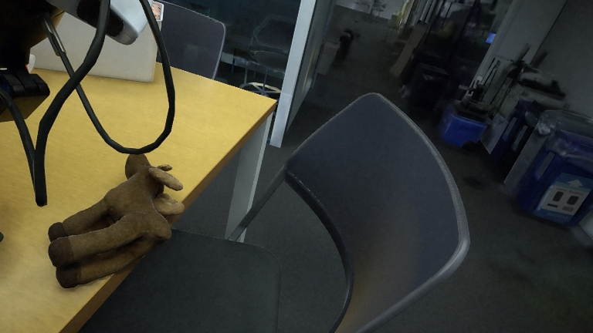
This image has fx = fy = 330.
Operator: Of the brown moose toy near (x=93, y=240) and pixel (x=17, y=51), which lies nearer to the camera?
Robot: Pixel (x=17, y=51).
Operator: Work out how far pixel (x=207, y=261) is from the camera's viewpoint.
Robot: 0.740 m.
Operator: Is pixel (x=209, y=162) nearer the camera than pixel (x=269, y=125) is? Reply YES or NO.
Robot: YES.
